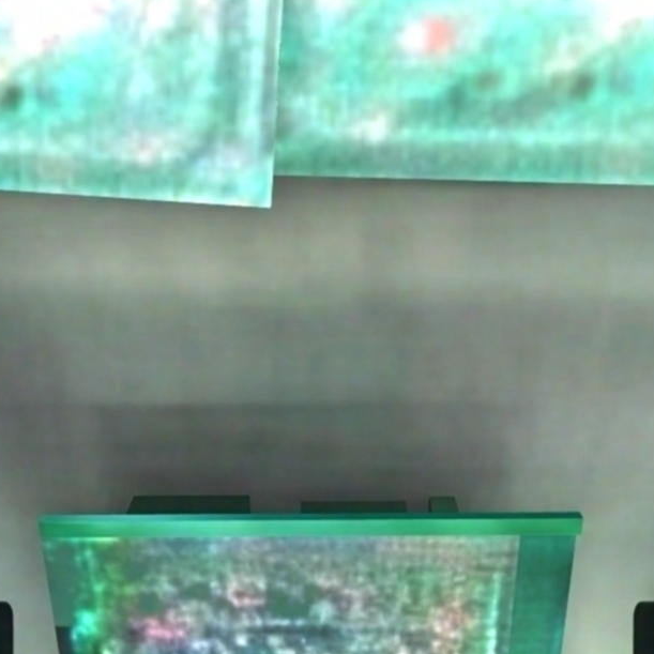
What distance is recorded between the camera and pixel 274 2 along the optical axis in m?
0.081

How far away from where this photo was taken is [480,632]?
0.107 meters

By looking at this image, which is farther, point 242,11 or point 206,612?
point 206,612

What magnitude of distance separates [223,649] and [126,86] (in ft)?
0.246

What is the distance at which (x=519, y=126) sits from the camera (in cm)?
8.4

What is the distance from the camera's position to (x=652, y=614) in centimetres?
9.8

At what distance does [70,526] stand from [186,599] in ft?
0.061

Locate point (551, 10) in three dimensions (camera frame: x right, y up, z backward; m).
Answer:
(0.023, 0.033, -0.080)

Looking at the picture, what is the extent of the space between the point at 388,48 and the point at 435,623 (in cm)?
7.5

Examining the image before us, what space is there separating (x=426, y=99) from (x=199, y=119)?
25 millimetres

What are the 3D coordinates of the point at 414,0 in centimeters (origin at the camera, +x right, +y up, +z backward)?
(0.9, 3.4, -8.1)

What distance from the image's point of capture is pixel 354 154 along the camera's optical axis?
0.087 metres

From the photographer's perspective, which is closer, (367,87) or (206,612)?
(367,87)

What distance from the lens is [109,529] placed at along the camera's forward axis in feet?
0.331

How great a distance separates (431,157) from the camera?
86 millimetres

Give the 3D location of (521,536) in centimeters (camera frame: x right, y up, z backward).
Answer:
(2.6, -2.7, -10.1)

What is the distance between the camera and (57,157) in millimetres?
87

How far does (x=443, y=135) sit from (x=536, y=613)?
6.6 cm

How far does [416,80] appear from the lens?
84 mm
